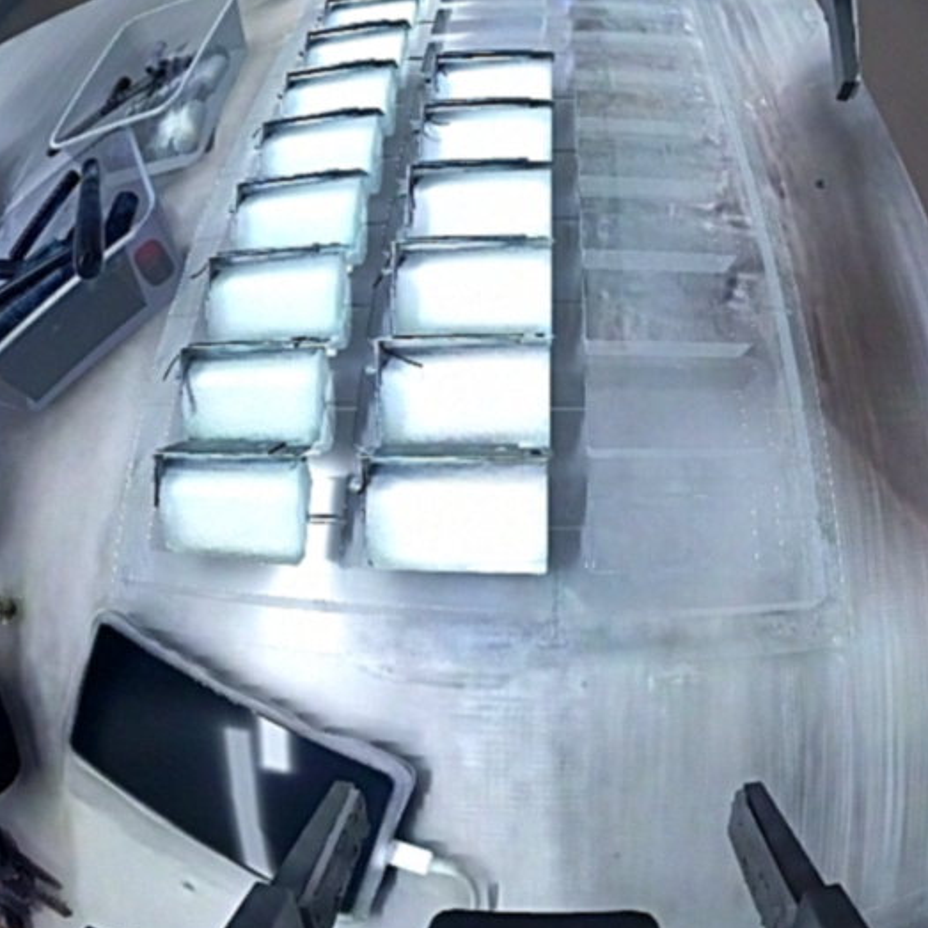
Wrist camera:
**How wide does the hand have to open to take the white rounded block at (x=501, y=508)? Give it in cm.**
4.8 centimetres

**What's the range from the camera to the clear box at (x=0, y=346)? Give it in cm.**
19.9 centimetres

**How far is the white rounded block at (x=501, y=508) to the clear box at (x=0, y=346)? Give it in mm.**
258 millimetres

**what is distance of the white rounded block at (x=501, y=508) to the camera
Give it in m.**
0.212 metres

